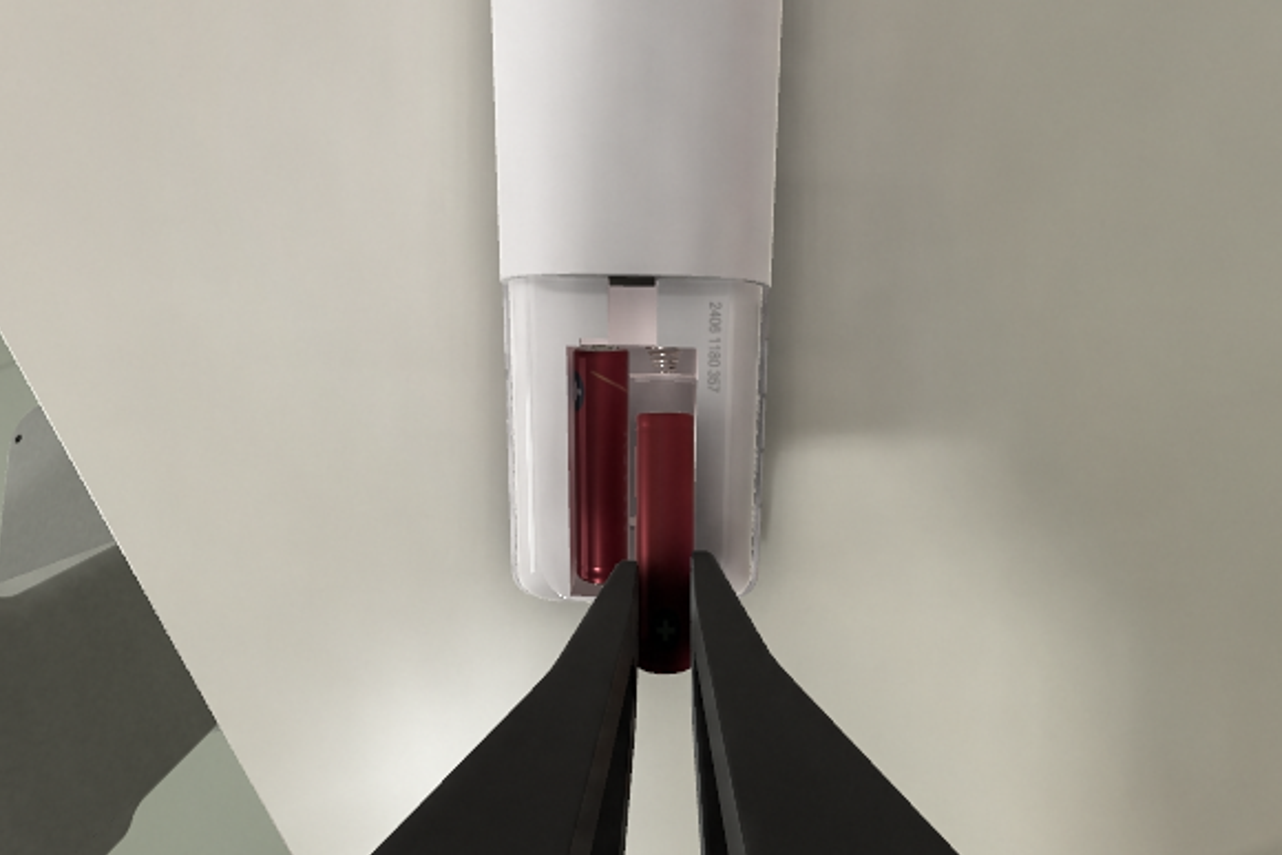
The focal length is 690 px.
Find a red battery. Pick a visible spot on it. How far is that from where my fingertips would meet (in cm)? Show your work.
Where the fingertips would meet: pixel (664, 585), depth ~ 11.5 cm
Red battery: pixel (666, 511), depth ~ 11.3 cm
Forward = object depth - fingertip depth = 11.3 - 11.5 = -0.2 cm
Right of the fingertips ~ 0.0 cm
Down from the fingertips ~ -1.3 cm
Total distance = sqrt(forward**2 + right**2 + down**2) = sqrt((-0.2)**2 + 0.0**2 + (-1.3)**2) = 1.3 cm
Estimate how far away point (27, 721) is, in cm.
41.8
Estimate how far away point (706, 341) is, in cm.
11.7
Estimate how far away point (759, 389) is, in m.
0.13
